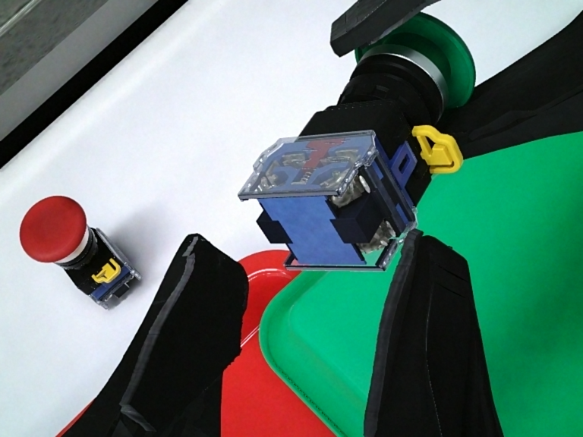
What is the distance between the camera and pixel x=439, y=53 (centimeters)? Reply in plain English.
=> Roughly 29.7 centimetres.
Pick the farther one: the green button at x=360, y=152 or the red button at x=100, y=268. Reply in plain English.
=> The red button is farther.
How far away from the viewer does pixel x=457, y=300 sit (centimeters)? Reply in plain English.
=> It's about 23.8 centimetres away.
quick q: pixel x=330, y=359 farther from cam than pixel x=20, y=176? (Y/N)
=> N
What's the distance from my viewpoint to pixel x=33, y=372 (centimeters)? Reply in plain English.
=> Pixel x=33, y=372 sits about 60.1 centimetres away.
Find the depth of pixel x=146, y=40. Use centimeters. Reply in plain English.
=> Pixel x=146, y=40 sits about 67.4 centimetres away.
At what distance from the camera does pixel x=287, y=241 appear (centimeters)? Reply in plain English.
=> It's roughly 27.5 centimetres from the lens.
